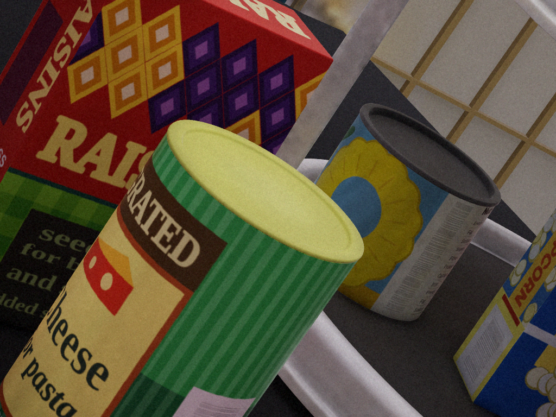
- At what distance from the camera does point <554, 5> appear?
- about 27.3 in
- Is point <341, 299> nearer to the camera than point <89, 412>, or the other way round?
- point <89, 412>
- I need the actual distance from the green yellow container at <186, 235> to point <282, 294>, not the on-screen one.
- about 1.2 in
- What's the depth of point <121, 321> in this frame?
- about 22.6 in
